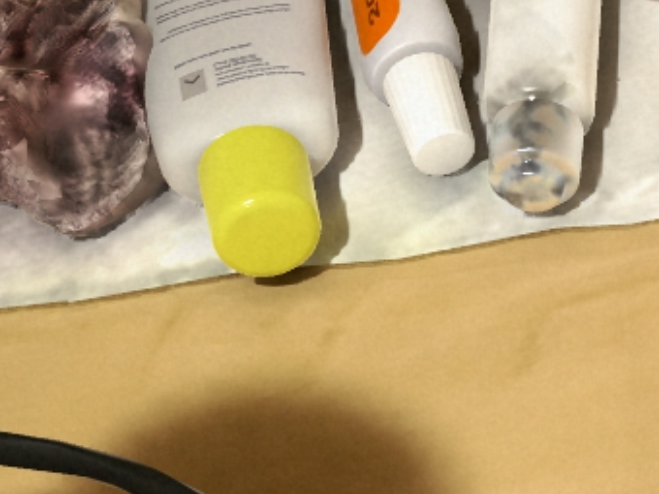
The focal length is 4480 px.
Q: Is the little squeeze tube @ column 406, row 39 at less than 200 centimeters from the camera?
A: Yes.
Q: How far off is the spot at pixel column 382, row 264 from whoever took this picture? Answer in a sentence.
A: In camera coordinates, the spot at pixel column 382, row 264 has a depth of 97.8 centimeters.
Q: Say the depth of the spot at pixel column 245, row 43. Answer in a sentence.
A: The camera depth at the spot at pixel column 245, row 43 is 99.8 centimeters.
Q: Between the spot at pixel column 347, row 266 and the little squeeze tube @ column 406, row 39, what's the distance? Answer in a sentence.
A: As the crow flies, the spot at pixel column 347, row 266 to the little squeeze tube @ column 406, row 39 is 5.3 centimeters.
Q: How far is the spot at pixel column 202, row 188 from me, looking through this camera? Answer in a sentence.
A: In camera coordinates, the spot at pixel column 202, row 188 has a depth of 97.5 centimeters.
Q: Is the spot at pixel column 347, row 266 more than 44 centimeters from where the picture was taken?
A: Yes.
